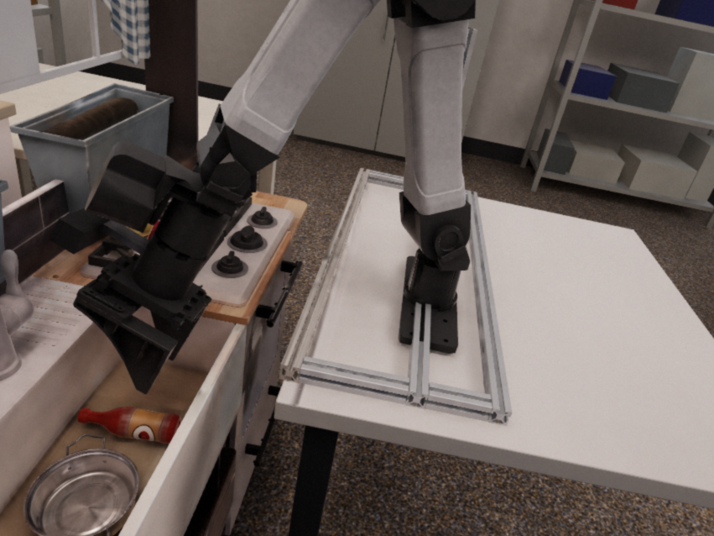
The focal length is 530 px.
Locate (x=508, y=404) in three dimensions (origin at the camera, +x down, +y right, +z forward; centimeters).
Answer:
(13.7, 15.2, 53.0)

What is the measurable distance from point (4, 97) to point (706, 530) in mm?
1909

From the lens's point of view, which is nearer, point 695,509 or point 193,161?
point 193,161

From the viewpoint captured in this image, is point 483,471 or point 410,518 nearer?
point 410,518

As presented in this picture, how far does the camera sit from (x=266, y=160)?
0.500 meters

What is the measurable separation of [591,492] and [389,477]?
469 millimetres

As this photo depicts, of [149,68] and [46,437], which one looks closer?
[46,437]

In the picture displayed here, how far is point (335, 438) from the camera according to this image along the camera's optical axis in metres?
0.551

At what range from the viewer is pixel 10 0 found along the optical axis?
56.4 cm

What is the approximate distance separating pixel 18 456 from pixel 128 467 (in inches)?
4.02

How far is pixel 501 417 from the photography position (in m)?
0.527

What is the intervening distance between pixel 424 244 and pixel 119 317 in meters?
0.322

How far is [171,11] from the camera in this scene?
2.714 ft

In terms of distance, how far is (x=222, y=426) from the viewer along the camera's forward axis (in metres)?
0.677

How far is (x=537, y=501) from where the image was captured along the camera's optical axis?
114.6 cm

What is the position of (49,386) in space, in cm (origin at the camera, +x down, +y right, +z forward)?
(12.2, -31.8, 57.2)

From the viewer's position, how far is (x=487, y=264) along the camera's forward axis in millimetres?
784
